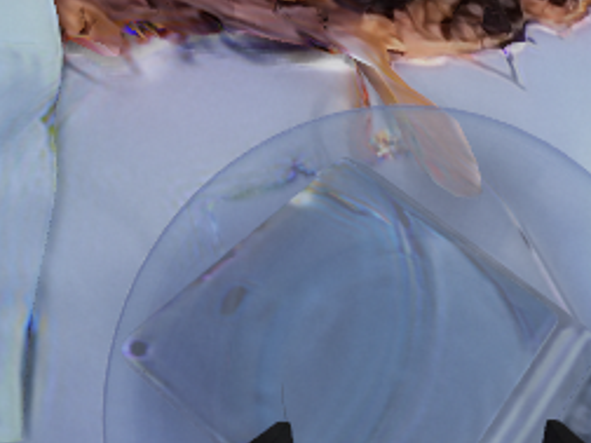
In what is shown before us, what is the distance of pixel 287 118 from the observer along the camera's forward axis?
13.43 inches

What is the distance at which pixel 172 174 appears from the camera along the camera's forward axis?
32.2 cm

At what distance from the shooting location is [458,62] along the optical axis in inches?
14.27

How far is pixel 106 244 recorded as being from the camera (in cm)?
30.0

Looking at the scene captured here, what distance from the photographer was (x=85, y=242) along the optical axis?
30.1cm

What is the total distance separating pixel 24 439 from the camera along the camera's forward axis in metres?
0.248

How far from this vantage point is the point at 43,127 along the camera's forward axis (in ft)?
1.111

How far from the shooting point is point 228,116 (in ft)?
1.131

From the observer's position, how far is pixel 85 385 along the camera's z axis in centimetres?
25.8
